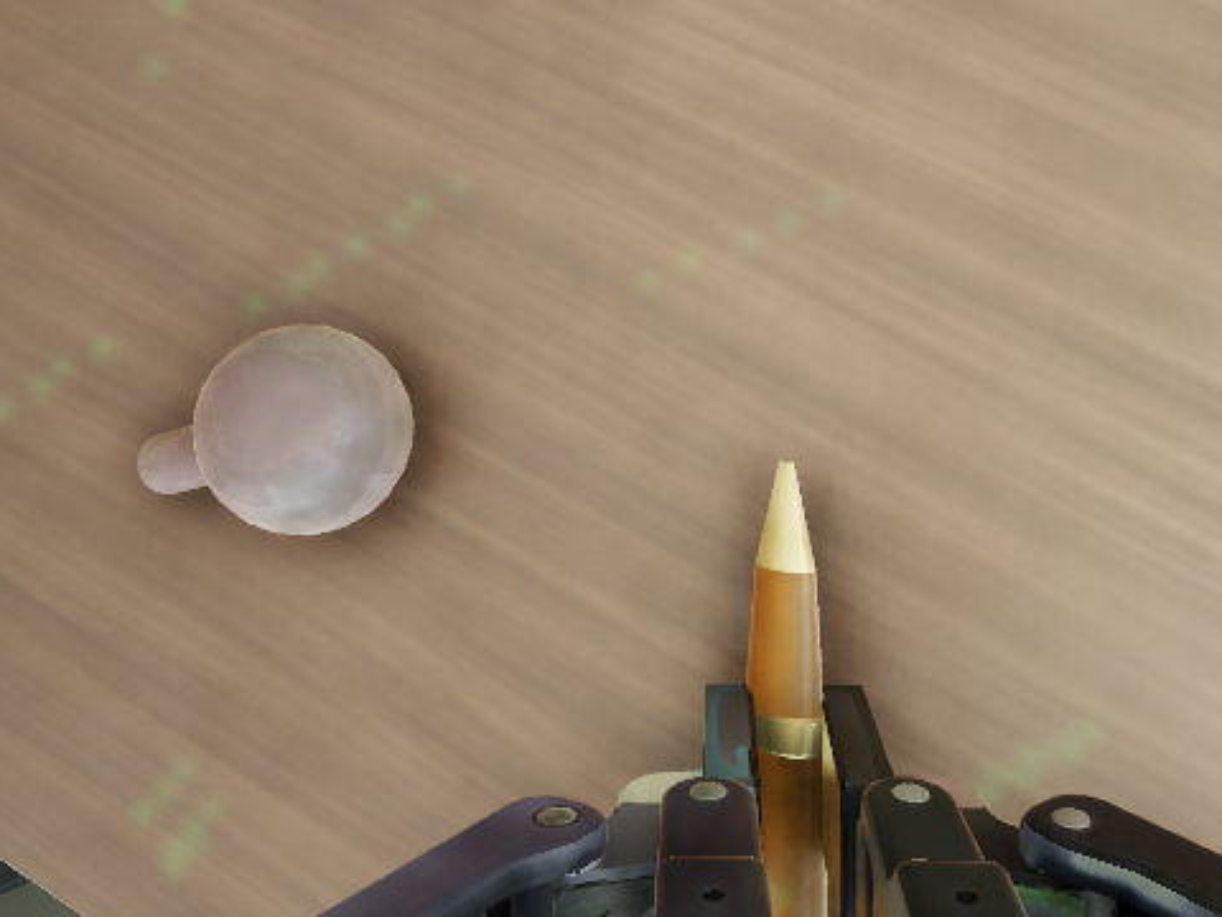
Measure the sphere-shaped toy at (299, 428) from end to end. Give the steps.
True size ≈ 3.4 cm
Edges: (201, 394), (404, 465)
Apparent size = √((404 − 201)² + (465 − 394)²) = 215 px
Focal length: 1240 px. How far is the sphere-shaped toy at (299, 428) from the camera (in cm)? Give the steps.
Depth = focal length × true size ÷ apparent size = 1240 × 3.4 ÷ 215 = 19.6 cm
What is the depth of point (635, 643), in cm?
21.7
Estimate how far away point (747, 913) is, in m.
0.122
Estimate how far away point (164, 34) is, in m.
0.239
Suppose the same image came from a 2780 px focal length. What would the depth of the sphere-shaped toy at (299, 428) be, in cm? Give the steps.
Depth = focal length × true size ÷ apparent size = 2780 × 3.4 ÷ 215 = 44.0 cm
